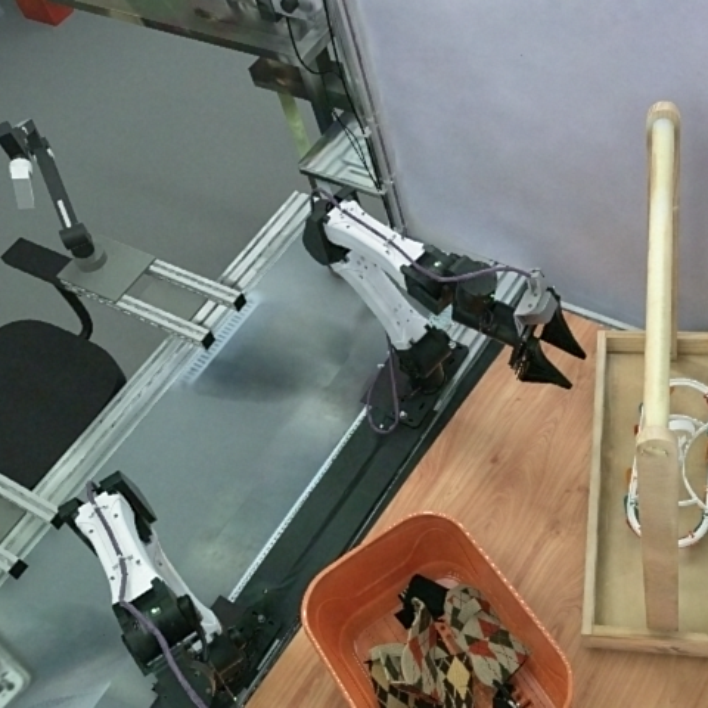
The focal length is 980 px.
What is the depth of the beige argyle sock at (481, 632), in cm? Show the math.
True span ≈ 7.7 cm
Opposite edges: (461, 649), (498, 619)
Span in the image = √((498 - 461)² + (649 - 619)²) = 48 px
Depth = focal length × true span / span in the image = 980 × 7.7 / 48 = 157.2 cm
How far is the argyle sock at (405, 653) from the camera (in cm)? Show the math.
True span ≈ 9.6 cm
Opposite edges: (371, 657), (434, 650)
Span in the image = √((434 - 371)² + (657 - 650)²) = 63 px
Depth = focal length × true span / span in the image = 980 × 9.6 / 63 = 149.3 cm
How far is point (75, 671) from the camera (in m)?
1.60
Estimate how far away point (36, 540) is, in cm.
176.2
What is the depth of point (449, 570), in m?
1.60
